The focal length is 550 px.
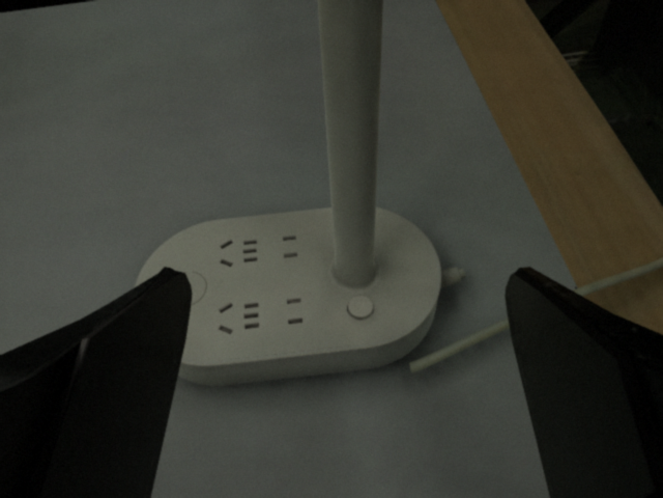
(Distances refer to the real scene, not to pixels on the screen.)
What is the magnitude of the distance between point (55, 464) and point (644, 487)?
89 millimetres

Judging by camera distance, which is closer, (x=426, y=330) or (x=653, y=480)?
(x=653, y=480)

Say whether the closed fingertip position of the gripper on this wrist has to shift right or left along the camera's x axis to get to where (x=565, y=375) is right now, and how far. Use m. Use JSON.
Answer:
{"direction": "right", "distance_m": 0.044}

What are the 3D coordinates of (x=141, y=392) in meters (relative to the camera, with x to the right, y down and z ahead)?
(-0.041, 0.031, 0.119)

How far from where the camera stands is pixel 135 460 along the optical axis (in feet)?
0.38

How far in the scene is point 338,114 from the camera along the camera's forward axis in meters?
0.21

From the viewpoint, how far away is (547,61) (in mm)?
497

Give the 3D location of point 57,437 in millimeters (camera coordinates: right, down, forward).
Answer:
(-43, 30, 87)

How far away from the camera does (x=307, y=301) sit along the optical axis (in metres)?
0.30

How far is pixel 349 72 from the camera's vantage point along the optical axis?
7.54 inches

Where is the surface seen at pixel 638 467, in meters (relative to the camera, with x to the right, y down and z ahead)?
(0.046, 0.033, 0.084)

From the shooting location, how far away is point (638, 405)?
85 millimetres

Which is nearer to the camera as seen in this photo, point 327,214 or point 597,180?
point 327,214

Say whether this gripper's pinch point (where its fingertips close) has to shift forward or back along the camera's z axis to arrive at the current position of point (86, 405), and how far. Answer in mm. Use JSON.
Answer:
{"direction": "back", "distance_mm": 49}

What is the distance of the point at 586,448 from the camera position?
102 millimetres

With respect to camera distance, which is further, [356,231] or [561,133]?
[561,133]

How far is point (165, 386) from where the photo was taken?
0.13 m

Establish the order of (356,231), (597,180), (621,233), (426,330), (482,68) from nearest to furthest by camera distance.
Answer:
(356,231) → (426,330) → (621,233) → (597,180) → (482,68)

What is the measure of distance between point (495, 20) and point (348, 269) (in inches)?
14.48

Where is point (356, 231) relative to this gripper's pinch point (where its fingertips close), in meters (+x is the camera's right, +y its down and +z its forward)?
(0.009, -0.013, 0.123)

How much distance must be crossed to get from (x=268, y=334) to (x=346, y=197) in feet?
0.30

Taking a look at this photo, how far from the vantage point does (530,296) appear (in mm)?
129

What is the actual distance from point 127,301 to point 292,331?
0.18 m

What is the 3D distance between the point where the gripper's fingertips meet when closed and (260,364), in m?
0.16

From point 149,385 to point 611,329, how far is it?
96 millimetres

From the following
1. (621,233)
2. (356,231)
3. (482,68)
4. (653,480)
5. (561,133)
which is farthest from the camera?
(482,68)
